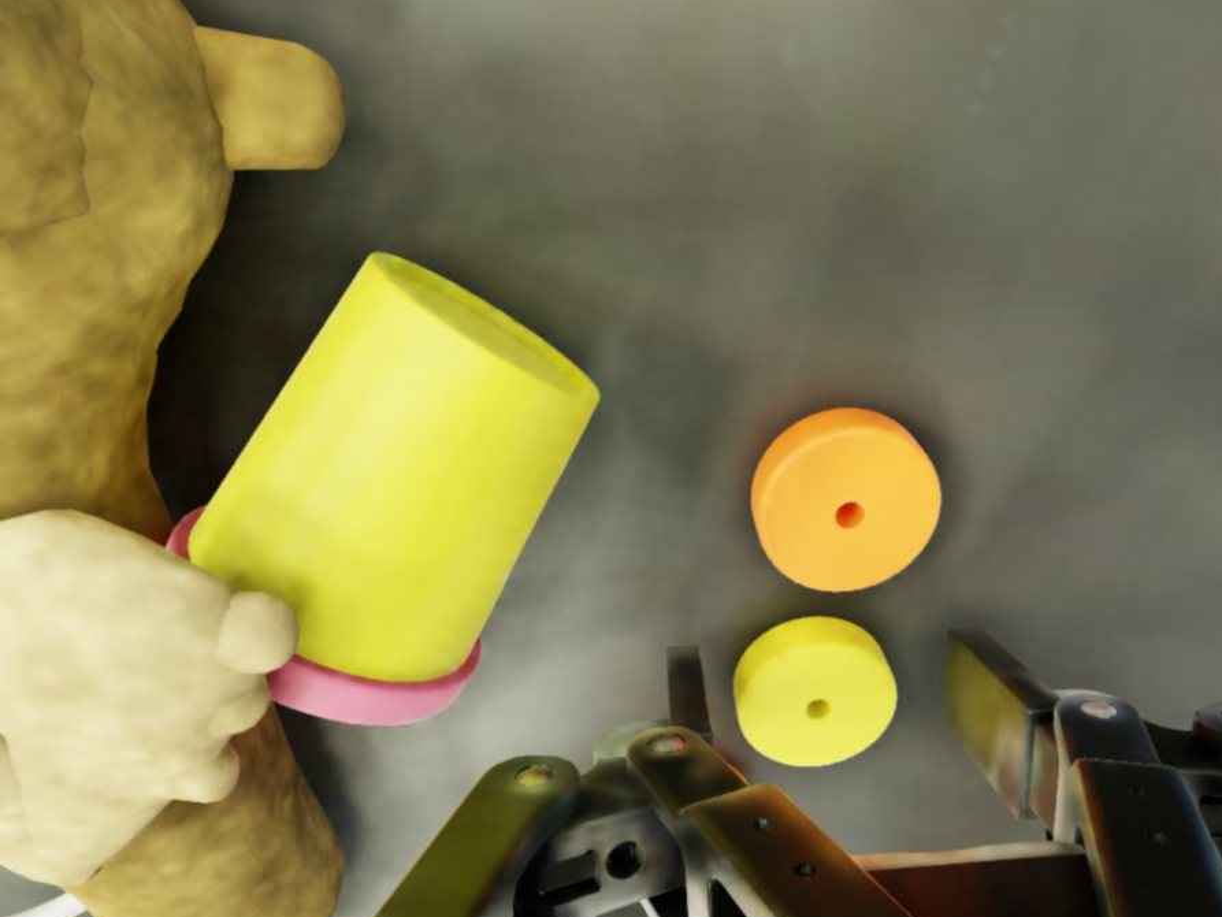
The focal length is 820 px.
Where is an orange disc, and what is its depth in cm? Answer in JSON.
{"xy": [821, 472], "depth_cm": 14.5}
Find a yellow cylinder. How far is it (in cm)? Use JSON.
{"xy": [366, 460], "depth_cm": 10.7}
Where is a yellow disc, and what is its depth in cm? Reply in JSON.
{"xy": [846, 690], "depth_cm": 17.1}
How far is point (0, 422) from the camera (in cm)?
9.7
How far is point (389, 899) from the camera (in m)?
0.09
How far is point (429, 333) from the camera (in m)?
0.10
